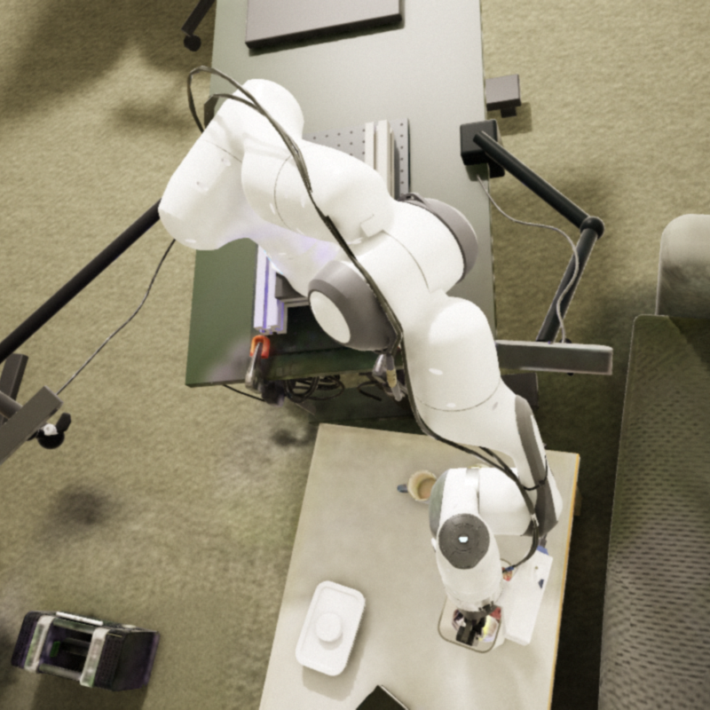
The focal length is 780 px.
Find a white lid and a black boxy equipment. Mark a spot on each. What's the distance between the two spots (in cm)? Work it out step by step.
White lid: pixel (338, 635), depth ≈ 148.7 cm
Black boxy equipment: pixel (117, 662), depth ≈ 191.1 cm
Gap in the image plane ≈ 63.6 cm
Depth gap = 191.1 − 148.7 = 42.4 cm
Straight-line distance = √(gap in the image plane² + depth gap²) = √(63.6² + 42.4²) = 76.4 cm
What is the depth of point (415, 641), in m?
1.488
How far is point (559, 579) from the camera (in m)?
1.463
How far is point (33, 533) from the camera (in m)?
2.266
